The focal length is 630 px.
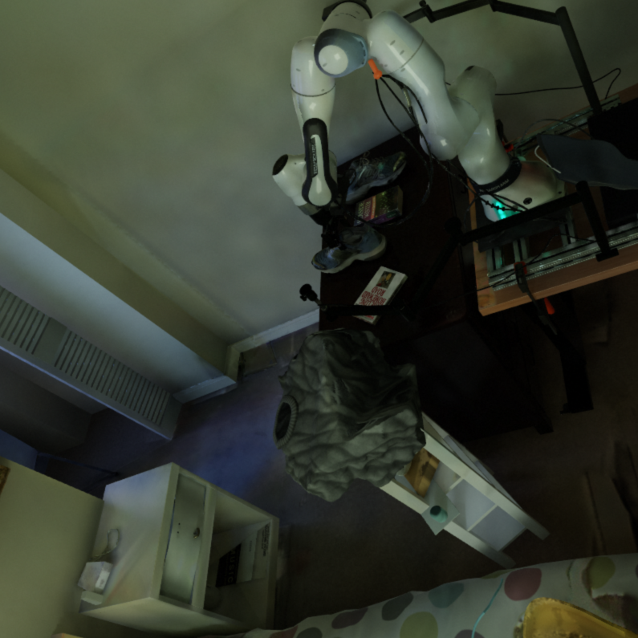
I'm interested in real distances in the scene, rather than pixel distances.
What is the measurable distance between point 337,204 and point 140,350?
1713 mm

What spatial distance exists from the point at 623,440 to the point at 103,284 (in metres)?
2.163

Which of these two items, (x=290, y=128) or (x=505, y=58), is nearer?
(x=505, y=58)

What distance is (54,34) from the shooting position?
2111 mm

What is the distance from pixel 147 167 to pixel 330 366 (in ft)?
4.821

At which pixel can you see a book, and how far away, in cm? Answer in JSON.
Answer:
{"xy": [380, 202], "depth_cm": 209.2}

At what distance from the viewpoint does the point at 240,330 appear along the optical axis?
3311 millimetres

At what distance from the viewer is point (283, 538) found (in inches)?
102.38

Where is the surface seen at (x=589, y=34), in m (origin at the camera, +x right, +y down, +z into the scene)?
(0.877, -0.922, 2.051)

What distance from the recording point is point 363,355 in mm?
1531

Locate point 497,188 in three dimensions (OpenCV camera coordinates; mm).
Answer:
(464, -338, 1639)

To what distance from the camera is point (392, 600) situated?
183.0 cm

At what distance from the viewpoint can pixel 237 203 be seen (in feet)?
8.674

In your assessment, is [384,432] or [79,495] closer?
[384,432]

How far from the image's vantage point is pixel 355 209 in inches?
86.90

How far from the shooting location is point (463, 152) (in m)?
1.610

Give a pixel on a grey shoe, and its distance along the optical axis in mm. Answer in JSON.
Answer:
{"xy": [369, 248], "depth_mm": 1969}

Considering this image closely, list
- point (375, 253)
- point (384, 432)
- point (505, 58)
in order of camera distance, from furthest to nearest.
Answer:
point (505, 58) > point (375, 253) > point (384, 432)

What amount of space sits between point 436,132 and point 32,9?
1433 millimetres
